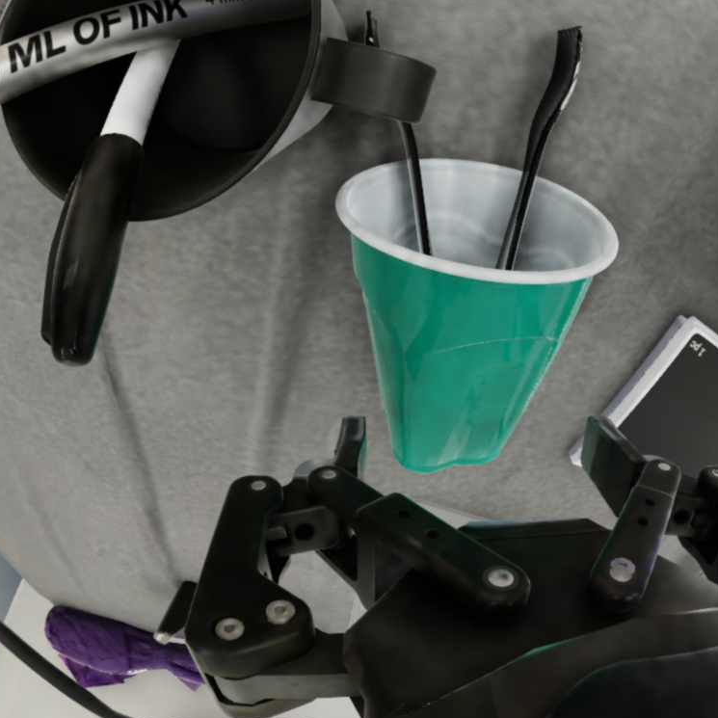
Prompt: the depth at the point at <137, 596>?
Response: approx. 43.7 cm

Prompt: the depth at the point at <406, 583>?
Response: approx. 8.1 cm

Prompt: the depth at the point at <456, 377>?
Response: approx. 14.7 cm

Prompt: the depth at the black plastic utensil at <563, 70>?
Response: approx. 14.3 cm

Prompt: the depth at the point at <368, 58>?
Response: approx. 8.4 cm

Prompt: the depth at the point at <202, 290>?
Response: approx. 22.1 cm

